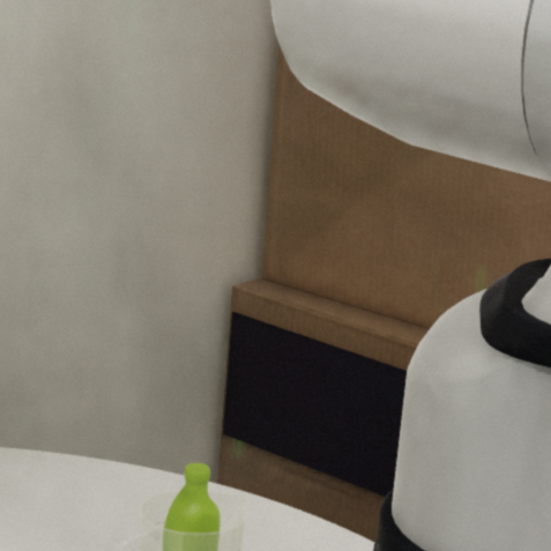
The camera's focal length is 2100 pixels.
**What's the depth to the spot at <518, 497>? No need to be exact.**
0.7 metres

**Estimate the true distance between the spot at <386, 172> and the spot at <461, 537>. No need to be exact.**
1.5 metres

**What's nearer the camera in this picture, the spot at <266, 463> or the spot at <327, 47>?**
the spot at <327, 47>

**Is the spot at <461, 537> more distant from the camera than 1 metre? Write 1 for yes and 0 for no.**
0

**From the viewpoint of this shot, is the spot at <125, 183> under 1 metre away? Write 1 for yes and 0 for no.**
0

